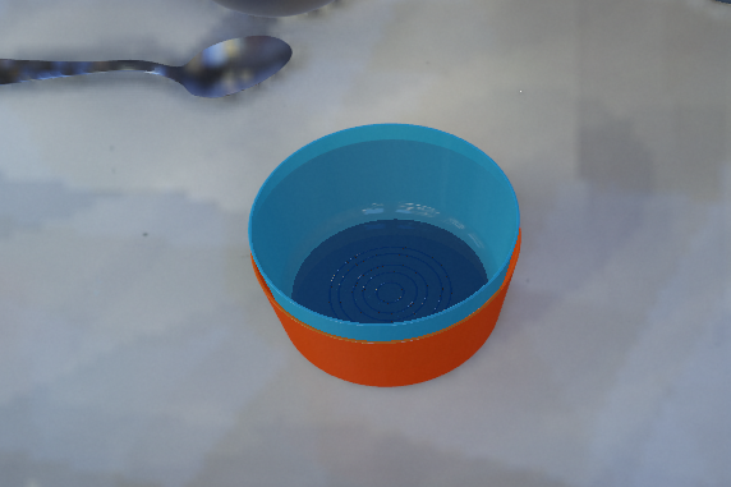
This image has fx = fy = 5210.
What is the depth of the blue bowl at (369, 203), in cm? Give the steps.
Actual size ≈ 11.9 cm
Edge pixels: (247, 231), (518, 231)
Size in the image = 518 − 247 = 271 px
Distance from the camera = focal length × actual size ÷ size in the image = 5210 × 11.9 ÷ 271 = 228.8 cm
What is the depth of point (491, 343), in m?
2.307
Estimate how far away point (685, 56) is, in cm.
240.8
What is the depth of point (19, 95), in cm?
243.5
